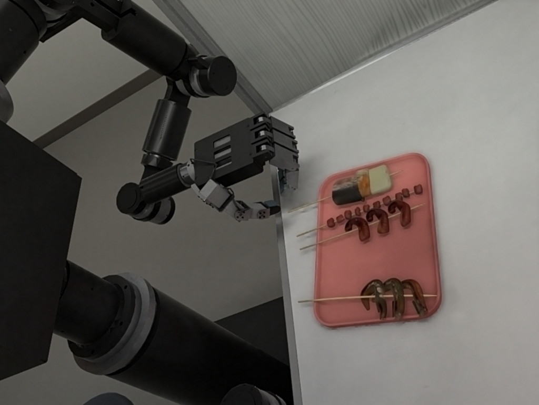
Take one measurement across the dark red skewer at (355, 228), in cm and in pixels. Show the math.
Physical size ≈ 23.0 cm
Endpoints: (299, 249), (422, 205)
Size in the image = √((422 - 299)² + (249 - 205)²) = 131 px
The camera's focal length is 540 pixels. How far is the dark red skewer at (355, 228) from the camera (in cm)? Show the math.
Distance from the camera = focal length · physical size / size in the image = 540 · 23.0 / 131 = 94.8 cm
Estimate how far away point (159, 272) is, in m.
2.35
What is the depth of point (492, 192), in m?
0.86
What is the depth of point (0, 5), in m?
0.78
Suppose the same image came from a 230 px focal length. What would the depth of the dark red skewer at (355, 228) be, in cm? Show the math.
Distance from the camera = focal length · physical size / size in the image = 230 · 23.0 / 131 = 40.4 cm
